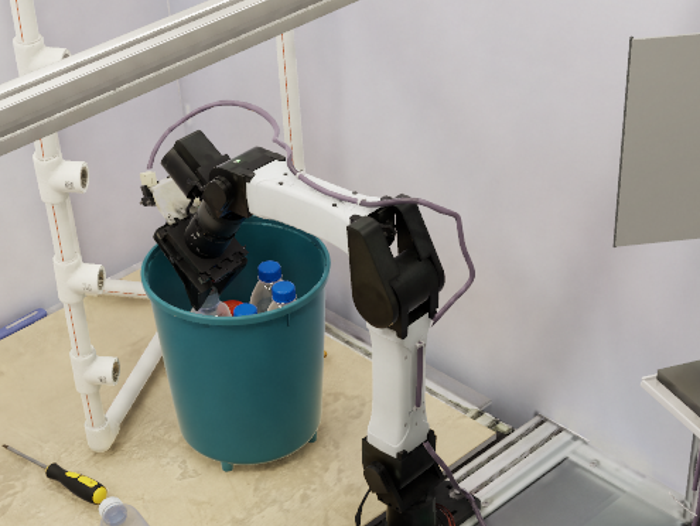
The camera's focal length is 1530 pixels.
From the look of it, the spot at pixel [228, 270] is 199 centimeters from the camera.
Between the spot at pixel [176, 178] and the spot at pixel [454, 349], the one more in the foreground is the spot at pixel [176, 178].
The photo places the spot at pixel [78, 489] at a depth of 202 centimeters.
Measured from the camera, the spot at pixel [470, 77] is 197 centimeters away.
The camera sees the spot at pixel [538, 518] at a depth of 196 centimeters.
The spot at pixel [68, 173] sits 184 centimeters from the camera.
